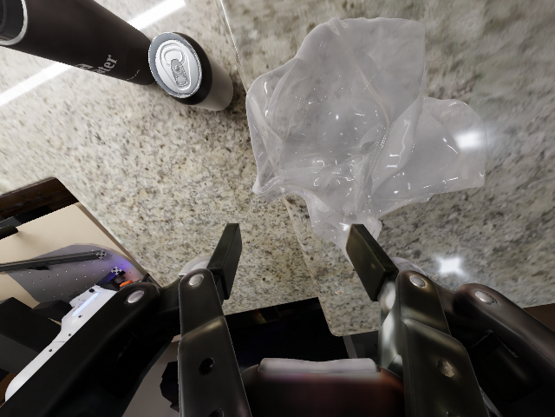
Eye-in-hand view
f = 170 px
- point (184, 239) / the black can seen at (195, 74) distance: 372 mm.
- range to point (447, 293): 63 mm.
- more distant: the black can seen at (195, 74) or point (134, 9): Point (134, 9).
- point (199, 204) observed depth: 387 mm.
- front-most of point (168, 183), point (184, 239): Point (168, 183).
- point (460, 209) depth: 252 mm.
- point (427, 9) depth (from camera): 158 mm.
